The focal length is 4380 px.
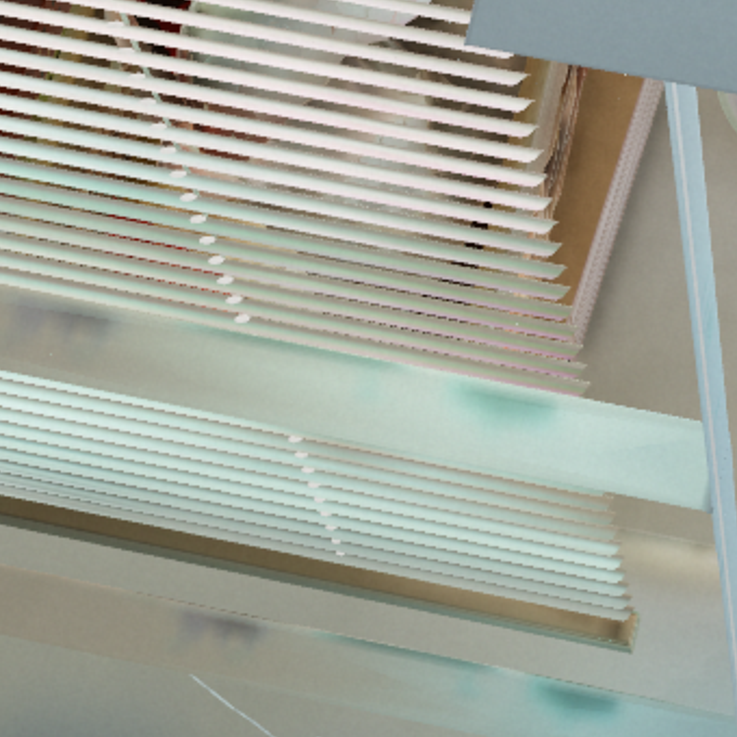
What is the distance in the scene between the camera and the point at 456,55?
1779 millimetres

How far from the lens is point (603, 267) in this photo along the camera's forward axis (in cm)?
188.0

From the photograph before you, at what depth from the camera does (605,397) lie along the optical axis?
6.129ft

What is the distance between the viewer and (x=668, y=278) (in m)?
1.88
